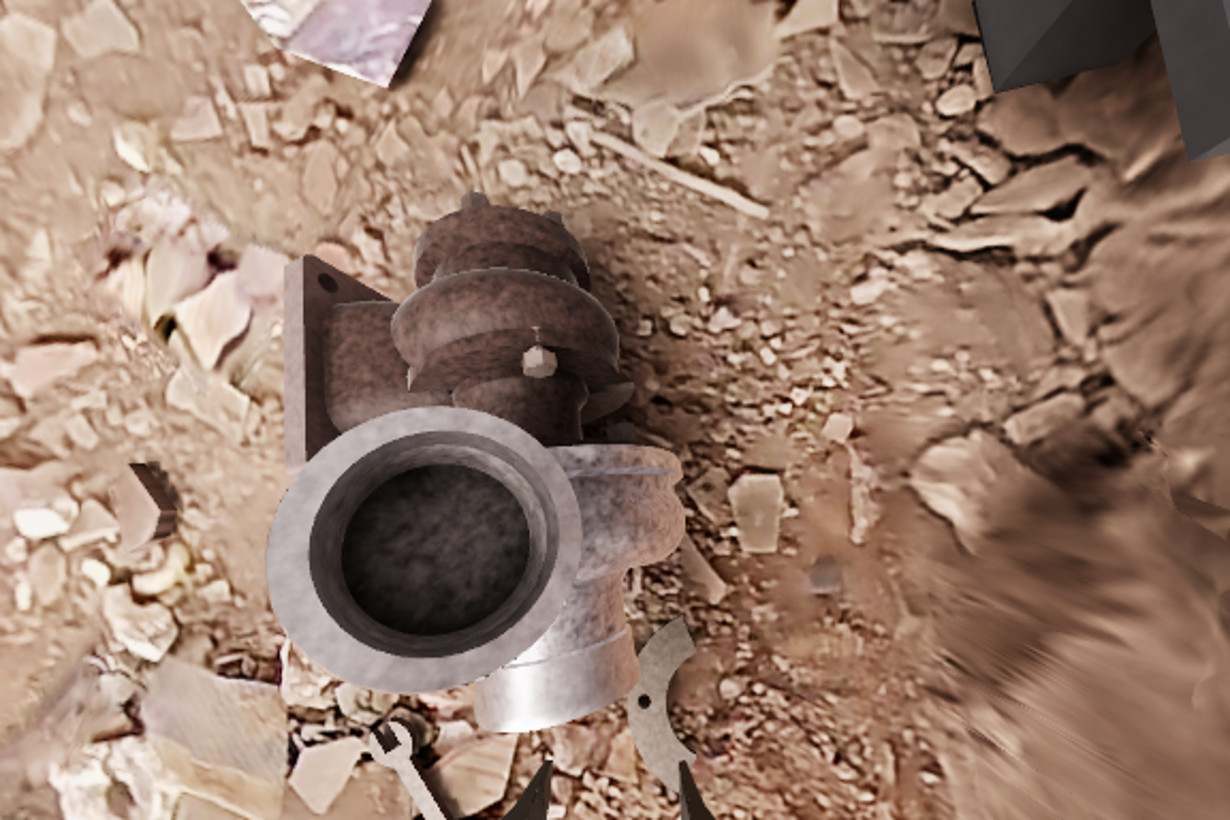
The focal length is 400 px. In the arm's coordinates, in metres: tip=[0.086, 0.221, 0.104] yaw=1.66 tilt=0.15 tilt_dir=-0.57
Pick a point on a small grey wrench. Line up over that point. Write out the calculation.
Small grey wrench: pixel (411, 767)
Going straight down, the gripper lands at: (630, 723)
Gap right in the image ≈ -0.108 m
Gap up in the image ≈ -0.018 m
Image right, in the arm's axes = (cos(yaw), sin(yaw)) = (cos(1.66), sin(1.66)) = (-0.089, 0.996)
Image up, in the arm's axes = (-sin(yaw), cos(yaw)) = (-0.996, -0.089)
Move = gap right × image right + gap up × image up = -0.108 × (-0.089, 0.996) + (-0.018) × (-0.996, -0.089) = (0.028, -0.106) m
Target = tip + move = (0.086, 0.221) + (0.028, -0.106) = (0.114, 0.115) m
Length of the move = √(0.028² + (-0.106)²) = 0.110 m
Lined up already (within 0.02 m)? 0.110 ≥ 0.02, so no
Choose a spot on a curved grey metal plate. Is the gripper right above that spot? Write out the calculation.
Curved grey metal plate: pixel (665, 761)
Going straight down, the gripper lands at: (630, 723)
Gap right in the image ≈ 0.017 m
Gap up in the image ≈ -0.018 m
Image right, in the arm's axes = (cos(yaw), sin(yaw)) = (cos(1.66), sin(1.66)) = (-0.089, 0.996)
Image up, in the arm's axes = (-sin(yaw), cos(yaw)) = (-0.996, -0.089)
Move = gap right × image right + gap up × image up = 0.017 × (-0.089, 0.996) + (-0.018) × (-0.996, -0.089) = (0.016, 0.019) m
Target = tip + move = (0.086, 0.221) + (0.016, 0.019) = (0.102, 0.240) m
Length of the move = √(0.016² + 0.019²) = 0.025 m
Lined up (within 0.02 m)? 0.025 ≥ 0.02, so no
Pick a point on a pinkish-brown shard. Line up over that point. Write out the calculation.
Pinkish-brown shard: pixel (148, 502)
Going straight down, the gripper lands at: (630, 723)
Gap right in the image ≈ -0.261 m
Gap up in the image ≈ 0.112 m
Image right, in the arm's axes = (cos(yaw), sin(yaw)) = (cos(1.66), sin(1.66)) = (-0.089, 0.996)
Image up, in the arm's axes = (-sin(yaw), cos(yaw)) = (-0.996, -0.089)
Move = gap right × image right + gap up × image up = -0.261 × (-0.089, 0.996) + 0.112 × (-0.996, -0.089) = (-0.088, -0.270) m
Target = tip + move = (0.086, 0.221) + (-0.088, -0.270) = (-0.002, -0.049) m
Length of the move = √((-0.088)² + (-0.270)²) = 0.284 m
Lined up already (within 0.02 m)? 0.284 ≥ 0.02, so no
